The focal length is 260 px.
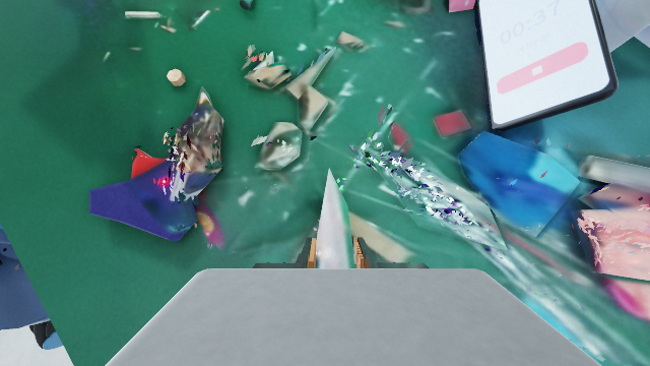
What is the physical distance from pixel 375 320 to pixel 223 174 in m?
0.196

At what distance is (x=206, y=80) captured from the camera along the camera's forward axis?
0.262 meters

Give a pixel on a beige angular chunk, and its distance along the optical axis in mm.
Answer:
(262,79), 251 mm

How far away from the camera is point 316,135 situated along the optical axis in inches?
9.68

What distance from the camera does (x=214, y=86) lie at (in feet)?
0.854

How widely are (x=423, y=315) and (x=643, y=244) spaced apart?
0.821 ft

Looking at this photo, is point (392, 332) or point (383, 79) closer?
point (392, 332)

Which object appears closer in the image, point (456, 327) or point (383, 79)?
point (456, 327)

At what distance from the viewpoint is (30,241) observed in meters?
0.220

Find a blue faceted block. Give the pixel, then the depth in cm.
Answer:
[519, 182], 22.9 cm

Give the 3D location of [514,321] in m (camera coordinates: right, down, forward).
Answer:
(0.059, 0.044, 0.080)

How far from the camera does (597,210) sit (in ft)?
0.711

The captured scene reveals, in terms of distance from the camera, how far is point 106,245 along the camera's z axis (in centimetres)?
21.9

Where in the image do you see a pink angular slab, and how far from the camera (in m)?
[612,241], 0.191 m

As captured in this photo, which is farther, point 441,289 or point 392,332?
point 441,289

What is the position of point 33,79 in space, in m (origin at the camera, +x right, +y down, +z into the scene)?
(-0.300, -0.106, 0.263)

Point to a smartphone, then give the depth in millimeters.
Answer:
(530, 66), 225 millimeters

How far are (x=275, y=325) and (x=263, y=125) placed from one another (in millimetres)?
202

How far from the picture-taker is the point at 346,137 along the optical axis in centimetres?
24.5

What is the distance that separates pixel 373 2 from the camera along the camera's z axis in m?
0.289

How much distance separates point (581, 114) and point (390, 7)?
22.4cm
